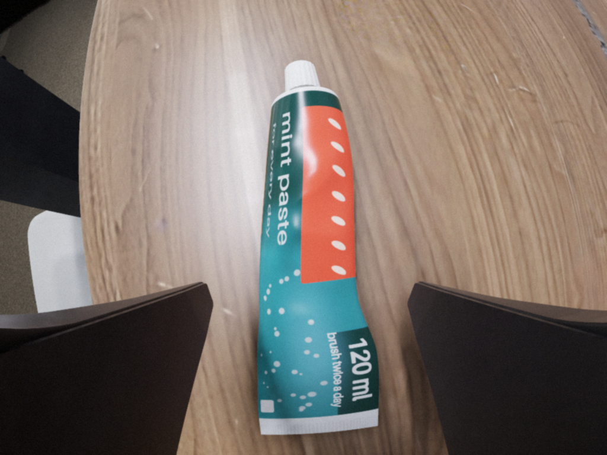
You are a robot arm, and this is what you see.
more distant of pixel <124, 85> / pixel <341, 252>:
pixel <124, 85>
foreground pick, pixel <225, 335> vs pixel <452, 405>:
pixel <452, 405>
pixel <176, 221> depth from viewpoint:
151 millimetres
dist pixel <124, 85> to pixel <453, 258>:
218 millimetres
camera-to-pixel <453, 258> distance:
149 millimetres
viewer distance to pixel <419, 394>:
142 millimetres
